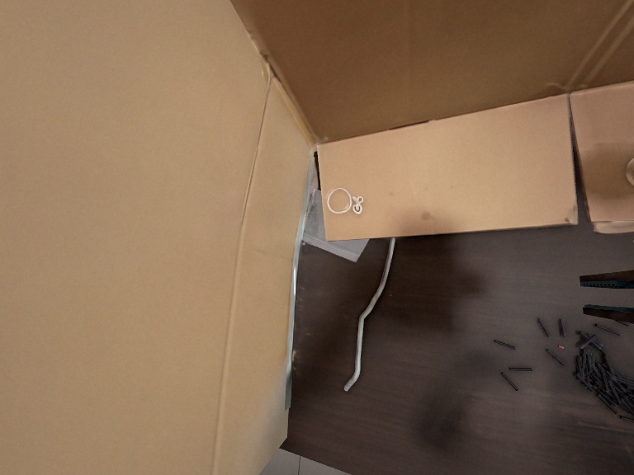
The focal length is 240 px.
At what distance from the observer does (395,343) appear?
371mm

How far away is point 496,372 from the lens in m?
0.324

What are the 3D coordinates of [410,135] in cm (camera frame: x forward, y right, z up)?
(40.9, 15.7, 17.1)

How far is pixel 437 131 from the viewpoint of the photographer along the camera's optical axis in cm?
39.6

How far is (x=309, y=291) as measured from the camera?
433 millimetres

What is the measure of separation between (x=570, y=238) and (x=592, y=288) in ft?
0.215

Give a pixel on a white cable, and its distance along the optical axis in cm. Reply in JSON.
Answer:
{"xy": [360, 324], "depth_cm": 38.1}

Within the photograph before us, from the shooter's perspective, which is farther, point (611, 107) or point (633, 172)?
point (611, 107)

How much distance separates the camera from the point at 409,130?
16.18 inches

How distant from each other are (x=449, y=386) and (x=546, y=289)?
184mm

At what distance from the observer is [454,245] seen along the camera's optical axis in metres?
0.371

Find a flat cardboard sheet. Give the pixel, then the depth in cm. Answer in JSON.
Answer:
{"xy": [445, 180], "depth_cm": 38.0}

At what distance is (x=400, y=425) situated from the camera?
1.140 ft

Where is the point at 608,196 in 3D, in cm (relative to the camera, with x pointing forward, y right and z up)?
(31.8, 38.0, 5.3)

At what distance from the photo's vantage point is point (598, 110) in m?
0.335

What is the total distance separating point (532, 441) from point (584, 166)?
363mm

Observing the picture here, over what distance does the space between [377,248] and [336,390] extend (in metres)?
0.235

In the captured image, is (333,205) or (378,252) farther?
(333,205)
